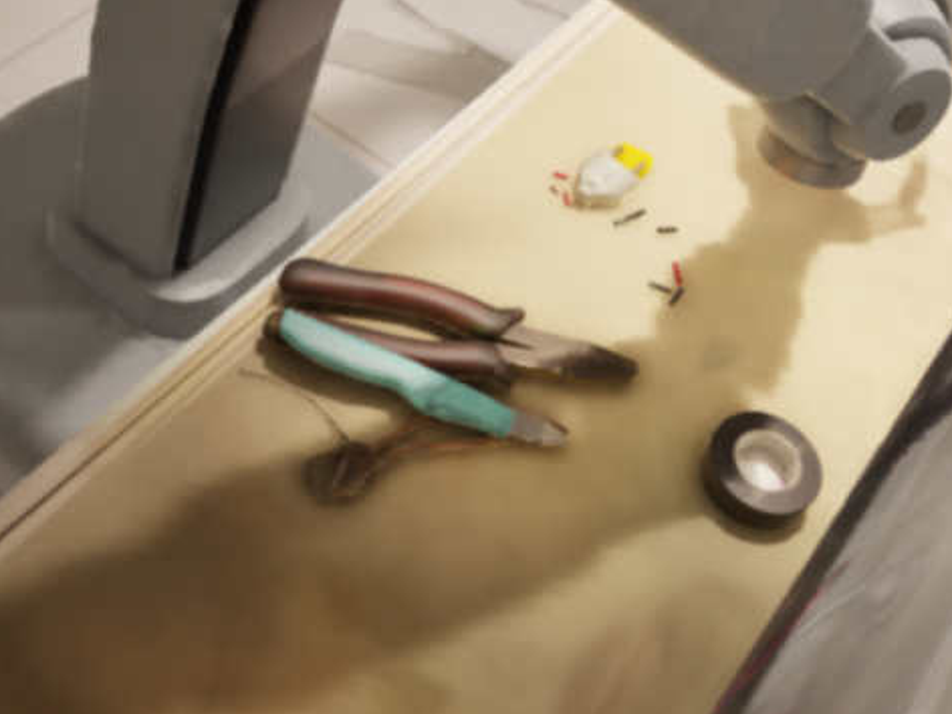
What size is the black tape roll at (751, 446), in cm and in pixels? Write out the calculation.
Real size ~ 6.5 cm
Opposite edges: (718, 427), (802, 512)
Size in pixels = sqrt((802 - 718)**2 + (512 - 427)**2) = 120 px
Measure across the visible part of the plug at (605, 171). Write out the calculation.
Real size ~ 3.6 cm
Opposite edges: (591, 157), (629, 195)
Size in pixels = sqrt((629 - 591)**2 + (195 - 157)**2) = 54 px
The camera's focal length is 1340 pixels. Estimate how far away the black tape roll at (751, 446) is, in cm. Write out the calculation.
Distance = focal length * real size / size in pixels = 1340 * 6.5 / 120 = 72.6 cm
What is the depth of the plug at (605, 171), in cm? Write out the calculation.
Distance = focal length * real size / size in pixels = 1340 * 3.6 / 54 = 89.3 cm
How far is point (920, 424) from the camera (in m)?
1.031
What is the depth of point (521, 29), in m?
2.222
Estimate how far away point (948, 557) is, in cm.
69.2
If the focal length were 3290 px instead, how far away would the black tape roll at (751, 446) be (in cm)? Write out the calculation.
Distance = focal length * real size / size in pixels = 3290 * 6.5 / 120 = 178.2 cm
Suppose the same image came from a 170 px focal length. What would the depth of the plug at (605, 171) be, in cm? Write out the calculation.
Distance = focal length * real size / size in pixels = 170 * 3.6 / 54 = 11.3 cm
